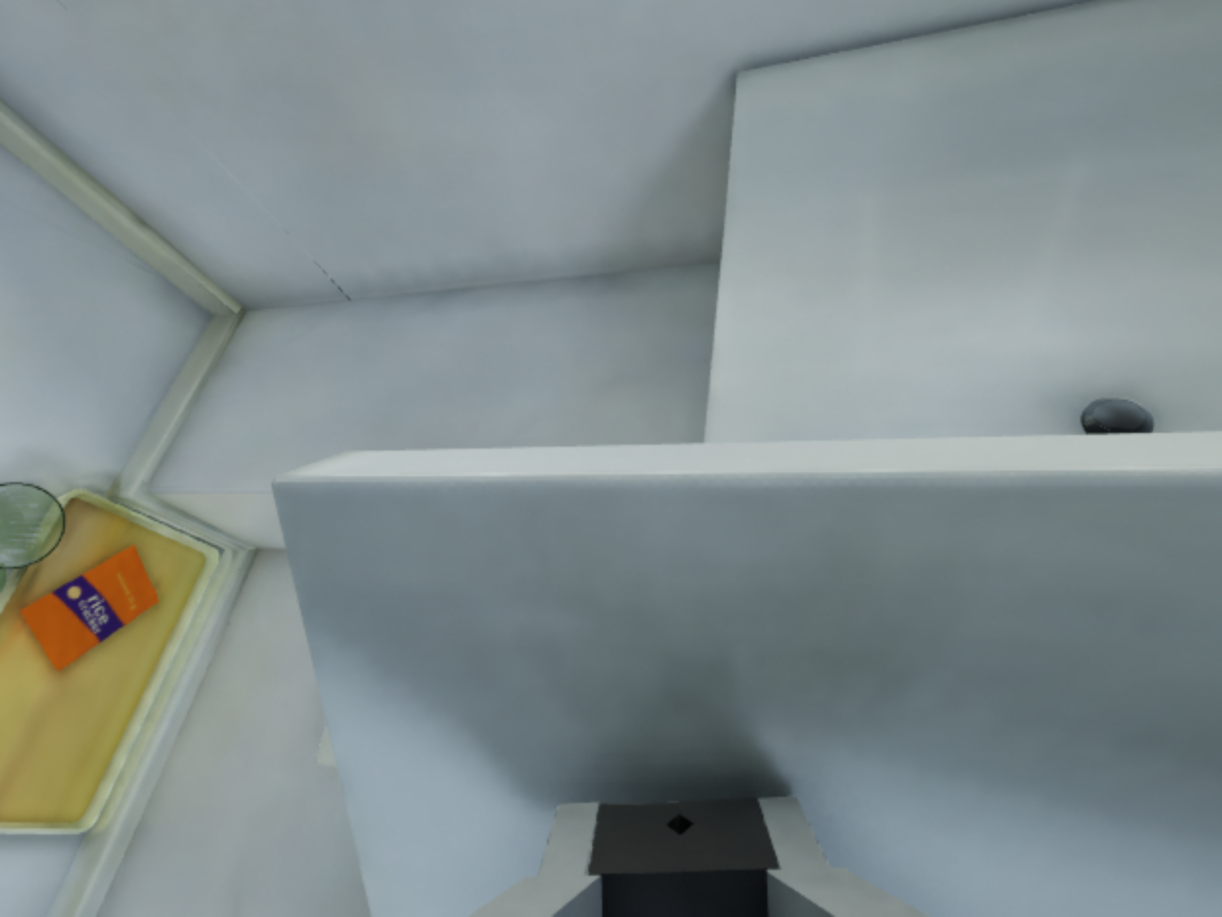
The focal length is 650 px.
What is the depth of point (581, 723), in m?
0.087
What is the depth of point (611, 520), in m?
0.078
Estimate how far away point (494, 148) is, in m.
0.639
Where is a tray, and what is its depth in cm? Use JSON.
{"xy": [0, 721], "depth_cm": 68.5}
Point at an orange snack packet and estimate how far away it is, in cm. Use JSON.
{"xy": [95, 601], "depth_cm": 76.1}
